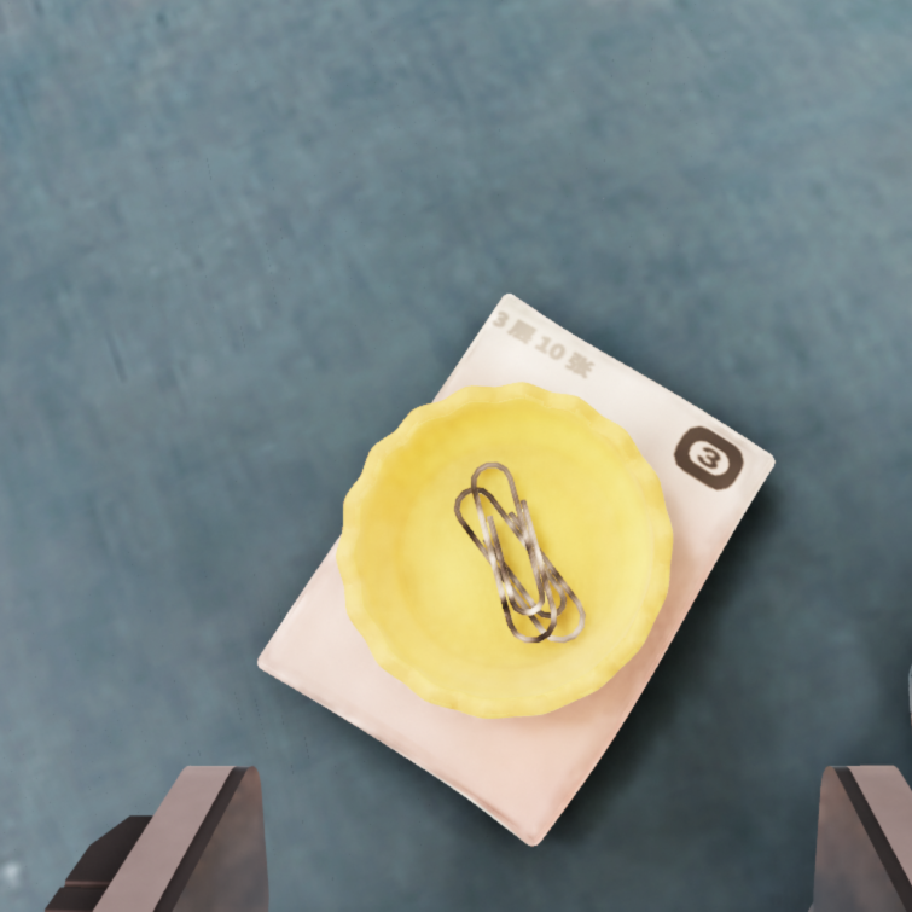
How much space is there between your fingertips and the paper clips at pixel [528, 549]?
5.4 centimeters.
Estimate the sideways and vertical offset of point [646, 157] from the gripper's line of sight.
Right 2.0 centimeters; up 7.4 centimeters.
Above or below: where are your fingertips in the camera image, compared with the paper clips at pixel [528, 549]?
Below.
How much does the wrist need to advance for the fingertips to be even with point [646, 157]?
11.4 centimeters.
